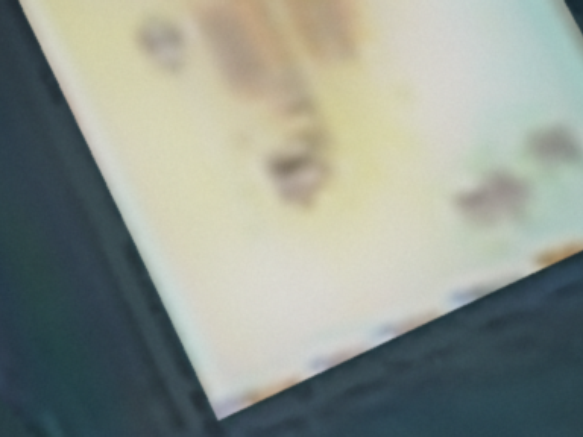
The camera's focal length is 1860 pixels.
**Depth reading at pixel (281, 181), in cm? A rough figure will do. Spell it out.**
Thirty-five centimetres.

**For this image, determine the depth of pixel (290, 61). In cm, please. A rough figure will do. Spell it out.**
Thirty-six centimetres.

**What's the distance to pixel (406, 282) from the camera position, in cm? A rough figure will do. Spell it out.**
Thirty-five centimetres.

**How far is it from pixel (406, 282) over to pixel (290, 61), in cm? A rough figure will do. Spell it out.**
Five centimetres.

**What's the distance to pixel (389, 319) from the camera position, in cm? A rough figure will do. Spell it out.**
Thirty-five centimetres.

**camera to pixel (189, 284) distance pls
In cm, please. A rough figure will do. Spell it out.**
Thirty-five centimetres.

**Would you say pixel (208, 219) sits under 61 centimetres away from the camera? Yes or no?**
Yes.

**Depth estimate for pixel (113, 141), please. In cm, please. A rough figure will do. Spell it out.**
Thirty-five centimetres.

